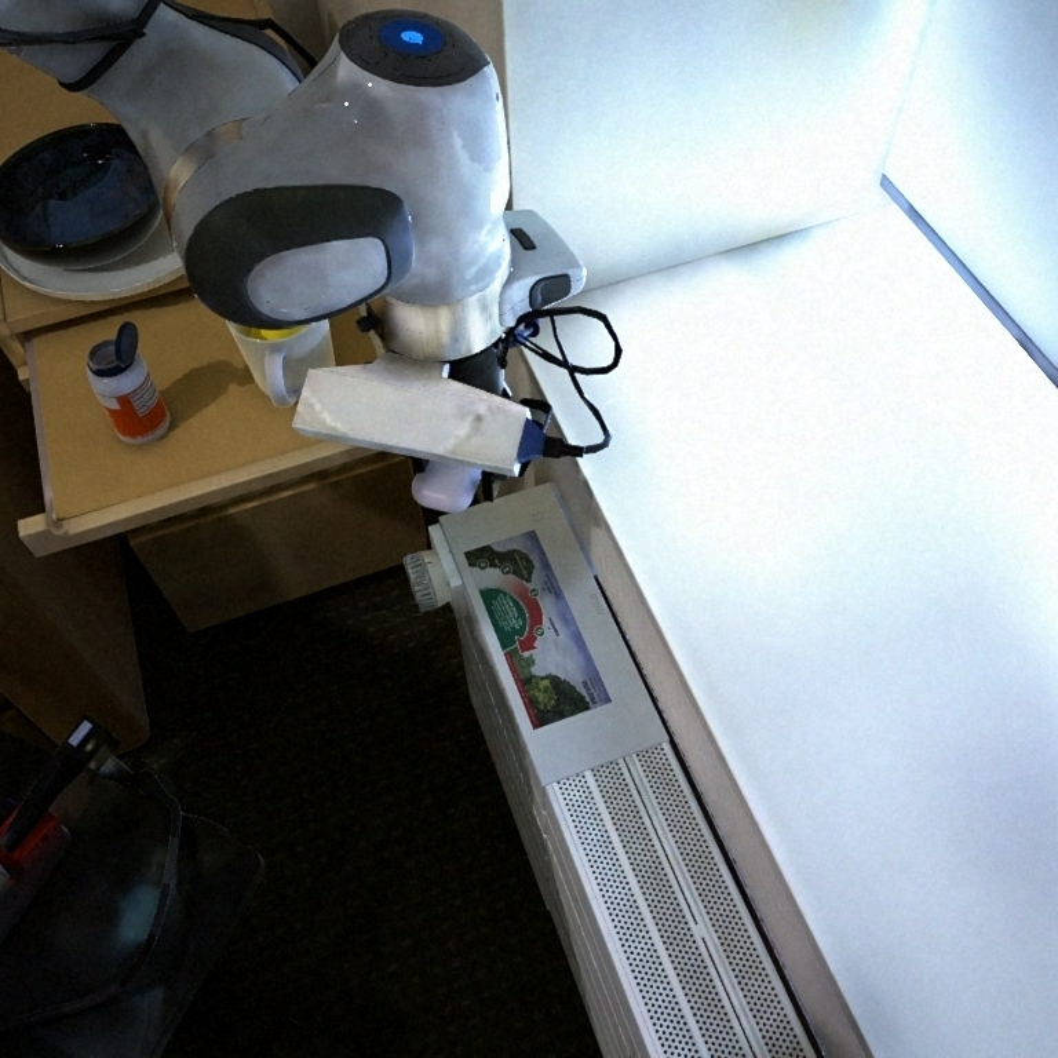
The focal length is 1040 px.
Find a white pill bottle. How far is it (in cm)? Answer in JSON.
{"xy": [121, 379], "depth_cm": 93.3}
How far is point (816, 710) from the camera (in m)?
0.745
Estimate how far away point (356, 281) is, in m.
0.518
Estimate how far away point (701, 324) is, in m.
0.959
